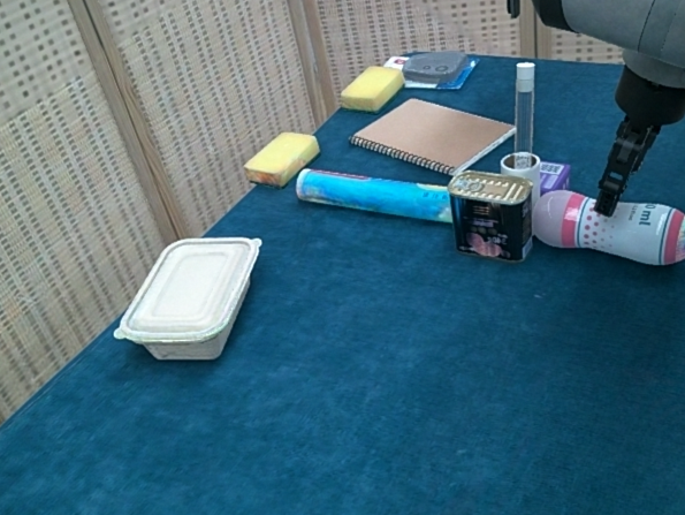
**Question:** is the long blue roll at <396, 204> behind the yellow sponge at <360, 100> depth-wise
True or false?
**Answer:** false

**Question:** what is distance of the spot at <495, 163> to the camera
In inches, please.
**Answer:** 44.5 in

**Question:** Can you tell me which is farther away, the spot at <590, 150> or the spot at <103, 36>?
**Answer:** the spot at <103, 36>

